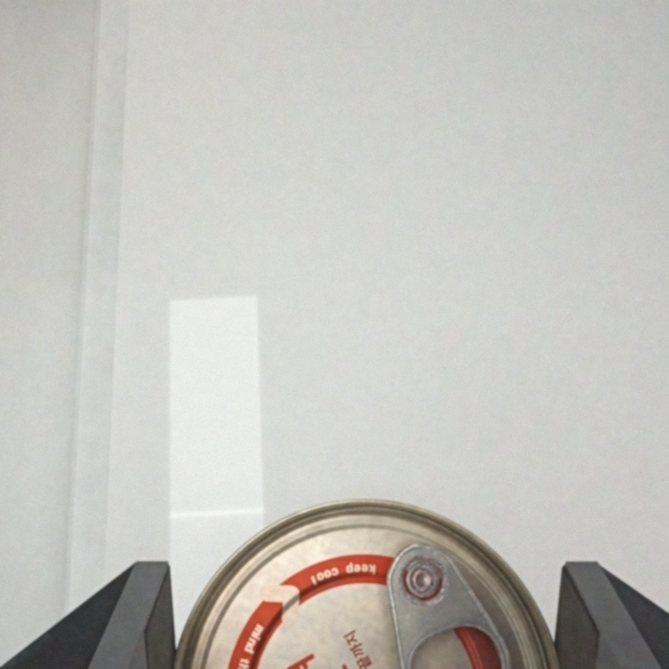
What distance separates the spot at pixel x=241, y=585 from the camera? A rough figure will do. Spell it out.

fourteen centimetres

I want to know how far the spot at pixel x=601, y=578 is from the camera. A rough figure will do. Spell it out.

thirteen centimetres

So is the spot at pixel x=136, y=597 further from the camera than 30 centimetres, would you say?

no

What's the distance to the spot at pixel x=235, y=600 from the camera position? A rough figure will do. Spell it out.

fourteen centimetres

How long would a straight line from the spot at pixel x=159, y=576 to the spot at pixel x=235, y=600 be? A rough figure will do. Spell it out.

two centimetres

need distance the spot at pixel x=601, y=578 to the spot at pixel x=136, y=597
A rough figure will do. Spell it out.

eight centimetres

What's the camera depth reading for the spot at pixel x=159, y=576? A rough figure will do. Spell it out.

thirteen centimetres

